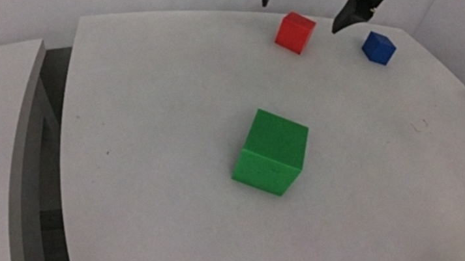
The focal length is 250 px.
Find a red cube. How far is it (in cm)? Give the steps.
Location: (300, 33)
Edges: (280, 25), (309, 39)
Apparent size = sqrt((309 - 280)^2 + (39 - 25)^2) = 32 px
Real size ≈ 5.6 cm
Distance from the camera = focal length * real size / apparent size = 250 * 5.6 / 32 = 43.8 cm
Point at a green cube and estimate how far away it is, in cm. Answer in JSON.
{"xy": [278, 139], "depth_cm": 20.6}
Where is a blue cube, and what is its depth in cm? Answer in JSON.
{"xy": [377, 49], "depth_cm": 48.5}
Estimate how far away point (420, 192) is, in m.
0.266
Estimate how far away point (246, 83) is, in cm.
32.8
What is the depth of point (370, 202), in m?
0.240
